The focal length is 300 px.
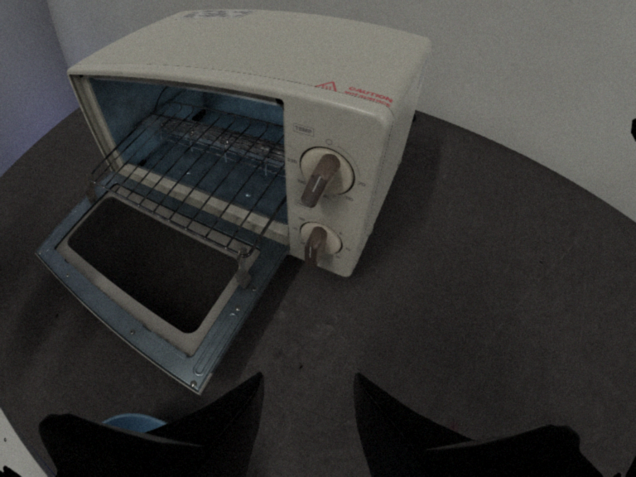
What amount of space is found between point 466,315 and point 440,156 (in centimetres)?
27.2

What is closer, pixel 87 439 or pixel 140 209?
pixel 87 439

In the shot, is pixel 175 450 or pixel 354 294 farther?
pixel 354 294

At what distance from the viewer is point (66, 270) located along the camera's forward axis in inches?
10.03

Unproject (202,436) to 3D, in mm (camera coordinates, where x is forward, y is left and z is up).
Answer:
(61, 29, -49)

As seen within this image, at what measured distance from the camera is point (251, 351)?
26.9cm

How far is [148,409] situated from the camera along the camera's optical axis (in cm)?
22.5

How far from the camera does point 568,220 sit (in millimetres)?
393

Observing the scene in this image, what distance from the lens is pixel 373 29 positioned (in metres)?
0.26

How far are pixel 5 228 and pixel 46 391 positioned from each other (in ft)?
1.09

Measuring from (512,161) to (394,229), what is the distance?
0.31 m

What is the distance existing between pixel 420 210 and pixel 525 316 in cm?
19.2

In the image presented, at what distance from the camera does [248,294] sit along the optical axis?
0.850ft

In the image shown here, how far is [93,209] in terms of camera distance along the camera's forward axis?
1.025 feet

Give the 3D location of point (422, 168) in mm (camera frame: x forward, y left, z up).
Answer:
(433, -158, 106)

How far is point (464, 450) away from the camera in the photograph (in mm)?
42

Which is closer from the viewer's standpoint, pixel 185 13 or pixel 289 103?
pixel 289 103
